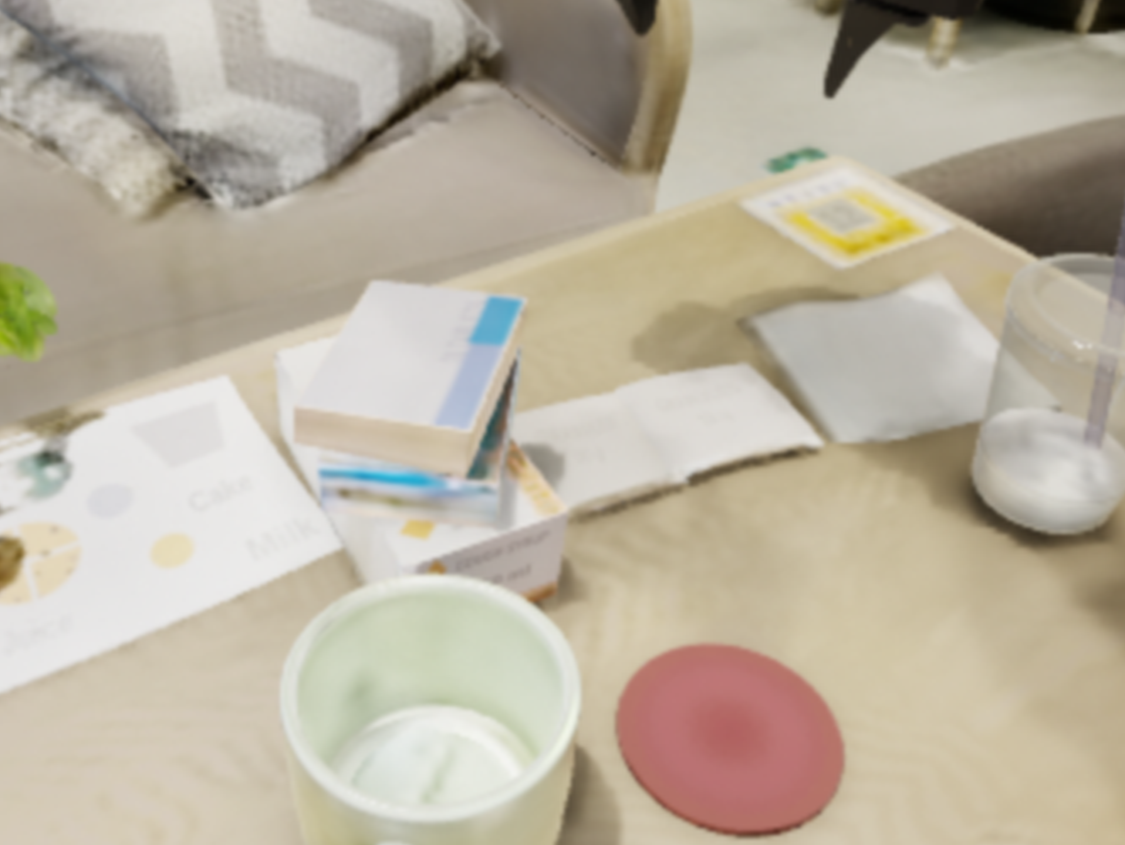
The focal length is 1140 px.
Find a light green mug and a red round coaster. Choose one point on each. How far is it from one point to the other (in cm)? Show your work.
Light green mug: at (423, 752), depth ≈ 45.0 cm
Red round coaster: at (724, 748), depth ≈ 45.2 cm
Offset across the image ≈ 11.9 cm
Depth offset = 45.2 − 45.0 = 0.2 cm
Straight-line distance = √(offset across the image² + depth offset²) = √(11.9² + 0.2²) = 11.9 cm
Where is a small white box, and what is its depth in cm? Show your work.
Position in the image: (454, 373)
Edges: (328, 353), (502, 389)
Size in the image = √((502 − 328)² + (389 − 353)²) = 178 px
Real size ≈ 7.6 cm
Depth = focal length × real size ÷ size in the image = 1140 × 7.6 ÷ 178 = 48.7 cm
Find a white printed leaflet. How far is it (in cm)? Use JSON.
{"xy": [8, 525], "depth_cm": 55.3}
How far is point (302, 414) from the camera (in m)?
0.462
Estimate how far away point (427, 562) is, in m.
0.465
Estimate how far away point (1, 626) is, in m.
0.505
